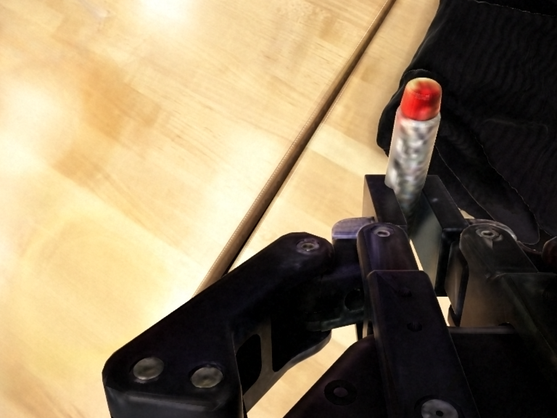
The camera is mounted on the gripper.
[request] Depth of the spot at pixel (x=336, y=32) minus depth of the red-capped marker seen at (x=410, y=150)?
[reply] 34.9 cm
[request] Assess if the spot at pixel (x=544, y=411) is at a larger distance from the camera than the spot at pixel (x=28, y=138). (Y/N)
[reply] N
[request] what is distance of the spot at pixel (x=76, y=213) to the camera
[reply] 48.7 cm
[request] What's the range from the camera to the spot at pixel (x=37, y=356)?
[reply] 46.4 cm
[request] Tell me how far it is between the spot at pixel (x=28, y=138) and the red-capped marker seen at (x=410, y=150).
[reply] 46.3 cm
[request] depth from camera for the spot at pixel (x=175, y=33)
[reply] 51.2 cm
[request] How far does the camera sit from the spot at pixel (x=248, y=101)?
[reply] 48.8 cm
